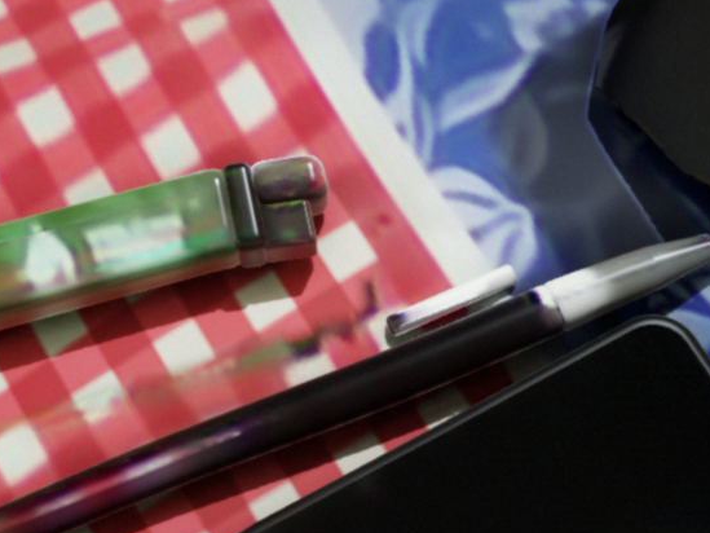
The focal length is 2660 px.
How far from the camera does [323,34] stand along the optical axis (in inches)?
20.23

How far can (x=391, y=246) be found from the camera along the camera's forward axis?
0.499 m

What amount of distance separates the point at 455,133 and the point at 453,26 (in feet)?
0.071

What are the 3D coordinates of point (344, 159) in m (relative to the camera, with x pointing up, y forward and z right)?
(0.020, 0.507, -0.002)

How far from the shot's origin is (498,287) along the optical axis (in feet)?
1.616

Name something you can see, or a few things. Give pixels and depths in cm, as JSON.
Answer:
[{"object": "black pen", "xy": [503, 337], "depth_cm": 48.3}, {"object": "green lighter", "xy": [13, 285], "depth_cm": 48.4}]

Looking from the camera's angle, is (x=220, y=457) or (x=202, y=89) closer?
(x=220, y=457)

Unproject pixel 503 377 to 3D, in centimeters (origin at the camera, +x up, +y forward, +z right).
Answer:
(-2.0, 49.1, 2.7)

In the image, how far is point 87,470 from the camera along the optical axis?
1.570 ft

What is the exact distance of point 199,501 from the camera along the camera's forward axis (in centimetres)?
48.3

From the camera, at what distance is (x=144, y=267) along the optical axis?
1.596ft

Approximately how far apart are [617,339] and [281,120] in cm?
8.0

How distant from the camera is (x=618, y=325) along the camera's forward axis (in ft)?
1.621

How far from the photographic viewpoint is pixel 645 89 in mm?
498

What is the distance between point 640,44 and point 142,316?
0.107 metres

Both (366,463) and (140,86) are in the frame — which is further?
(140,86)

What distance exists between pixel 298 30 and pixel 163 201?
0.048m
